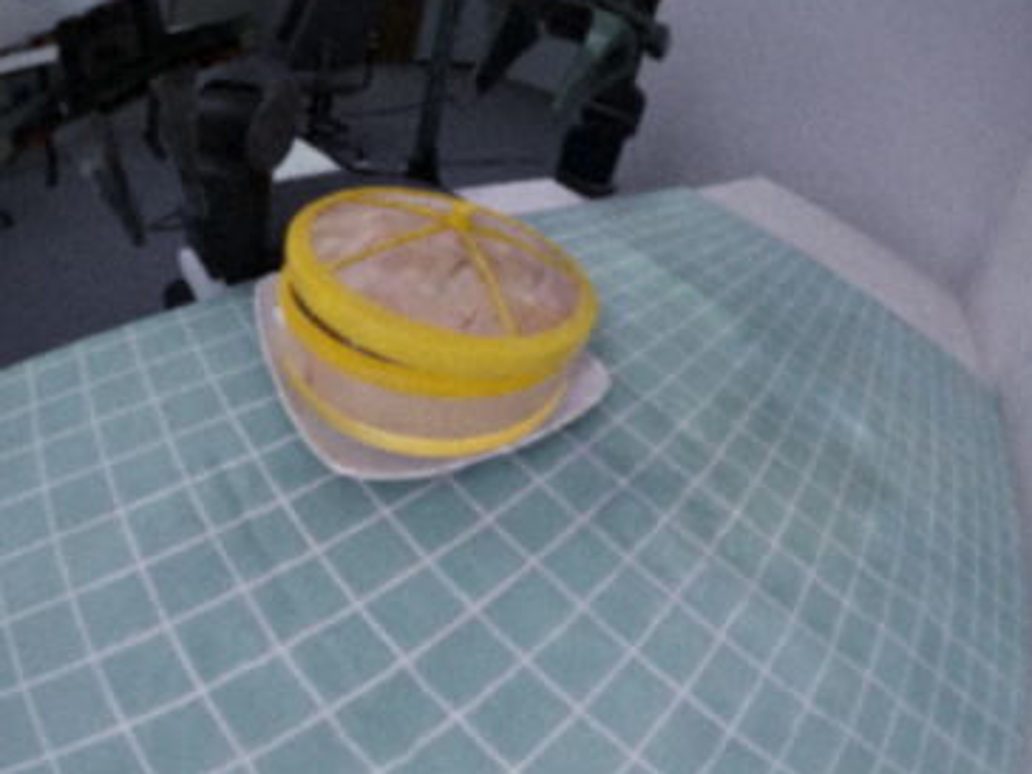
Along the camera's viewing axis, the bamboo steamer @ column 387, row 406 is 0.278 m out.
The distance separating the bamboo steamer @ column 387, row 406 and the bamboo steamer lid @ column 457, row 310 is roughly 0.068 m.
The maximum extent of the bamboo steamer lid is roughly 0.201 m.
